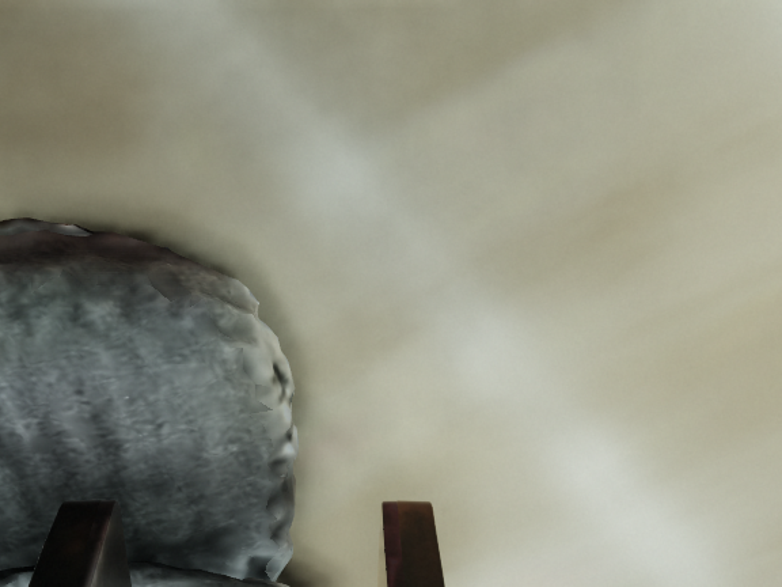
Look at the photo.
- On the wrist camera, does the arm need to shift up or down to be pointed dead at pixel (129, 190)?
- Up.
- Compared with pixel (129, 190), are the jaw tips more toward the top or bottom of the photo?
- Bottom.
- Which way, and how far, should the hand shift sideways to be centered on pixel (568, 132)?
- Right: 4 cm.
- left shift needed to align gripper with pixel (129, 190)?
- Yes.
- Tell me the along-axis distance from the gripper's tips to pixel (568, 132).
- 2 cm.
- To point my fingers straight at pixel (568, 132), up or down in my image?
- Up.
